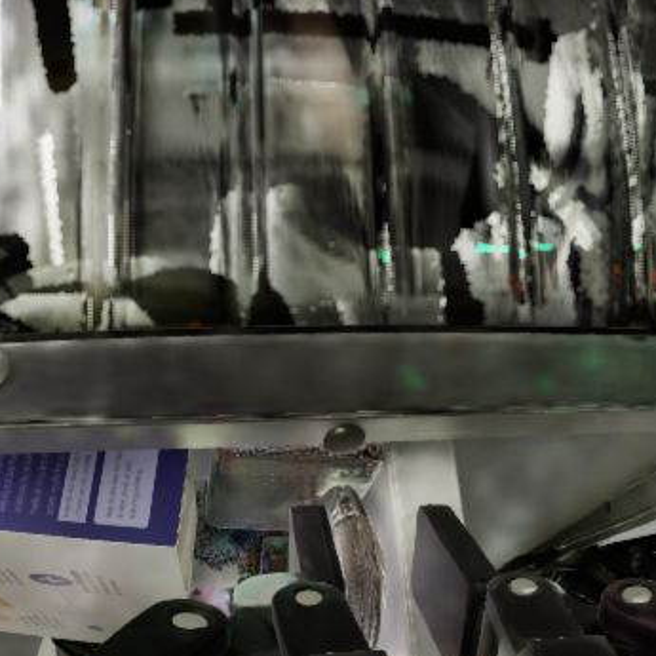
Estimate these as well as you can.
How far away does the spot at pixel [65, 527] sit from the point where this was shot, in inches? roughly 6.2 in
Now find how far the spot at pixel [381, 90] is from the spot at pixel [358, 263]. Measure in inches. roughly 1.5 in
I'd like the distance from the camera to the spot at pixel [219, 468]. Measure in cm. roughly 18.2 cm
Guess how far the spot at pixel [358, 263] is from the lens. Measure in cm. roughly 15.0 cm
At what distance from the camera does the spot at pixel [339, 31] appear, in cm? roughly 15.3 cm
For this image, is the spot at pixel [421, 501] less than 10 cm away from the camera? no
